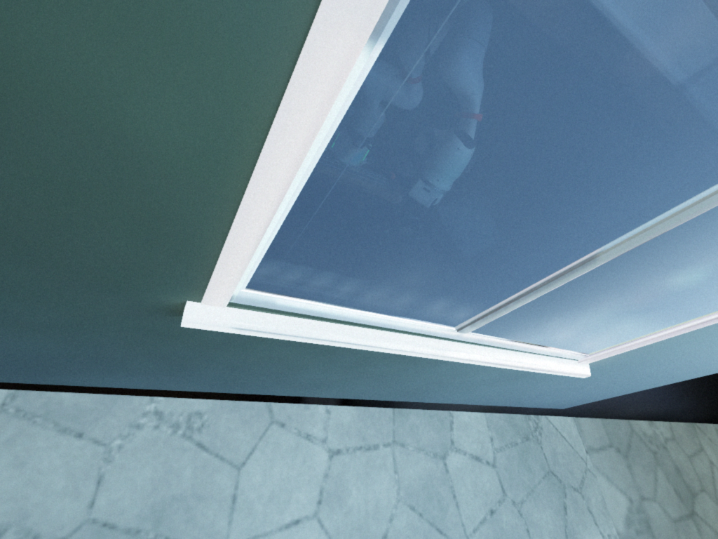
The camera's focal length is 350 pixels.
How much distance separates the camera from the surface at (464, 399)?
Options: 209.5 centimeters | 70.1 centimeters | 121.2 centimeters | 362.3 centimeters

209.5 centimeters

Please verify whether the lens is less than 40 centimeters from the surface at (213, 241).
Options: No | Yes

No

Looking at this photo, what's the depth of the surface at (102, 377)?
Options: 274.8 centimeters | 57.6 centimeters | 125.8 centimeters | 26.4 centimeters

125.8 centimeters

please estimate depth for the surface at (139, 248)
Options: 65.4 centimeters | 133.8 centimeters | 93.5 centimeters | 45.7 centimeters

65.4 centimeters

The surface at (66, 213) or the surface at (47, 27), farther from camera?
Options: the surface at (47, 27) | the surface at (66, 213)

the surface at (66, 213)

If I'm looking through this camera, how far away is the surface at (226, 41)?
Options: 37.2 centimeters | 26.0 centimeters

37.2 centimeters

